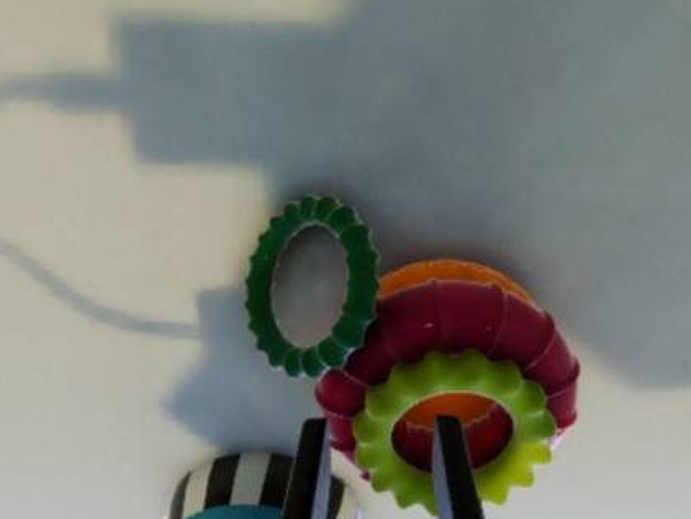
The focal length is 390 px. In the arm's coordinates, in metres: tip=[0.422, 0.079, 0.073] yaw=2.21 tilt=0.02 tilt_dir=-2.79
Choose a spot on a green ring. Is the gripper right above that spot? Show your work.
Green ring: at (343, 329)
Where the gripper would land: (381, 375)
Gap right in the picture ≈ -0.011 m
Gap up in the picture ≈ 0.021 m
Picture right, in the arm's axes = (cos(yaw), sin(yaw)) = (cos(2.21), sin(2.21)) = (-0.597, 0.803)
Picture up, in the arm's axes = (-sin(yaw), cos(yaw)) = (-0.803, -0.597)
Move = gap right × picture right + gap up × picture up = -0.011 × (-0.597, 0.803) + 0.021 × (-0.803, -0.597) = (-0.010, -0.021) m
Target = tip + move = (0.422, 0.079) + (-0.010, -0.021) = (0.412, 0.058) m
Distance to move = √((-0.010)² + (-0.021)²) = 0.023 m
Lined up (within 0.02 m)? 0.023 ≥ 0.02, so no
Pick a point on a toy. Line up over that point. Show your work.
Toy: at (197, 488)
Where the gripper would land: (381, 375)
Gap right in the picture ≈ -0.089 m
Gap up in the picture ≈ -0.095 m
Picture right, in the arm's axes = (cos(yaw), sin(yaw)) = (cos(2.21), sin(2.21)) = (-0.597, 0.803)
Picture up, in the arm's axes = (-sin(yaw), cos(yaw)) = (-0.803, -0.597)
Move = gap right × picture right + gap up × picture up = -0.089 × (-0.597, 0.803) + (-0.095) × (-0.803, -0.597) = (0.129, -0.015) m
Target = tip + move = (0.422, 0.079) + (0.129, -0.015) = (0.551, 0.064) m
Distance to move = √(0.129² + (-0.015)²) = 0.130 m
Lined up before moving (within 0.02 m)? 0.130 ≥ 0.02, so no
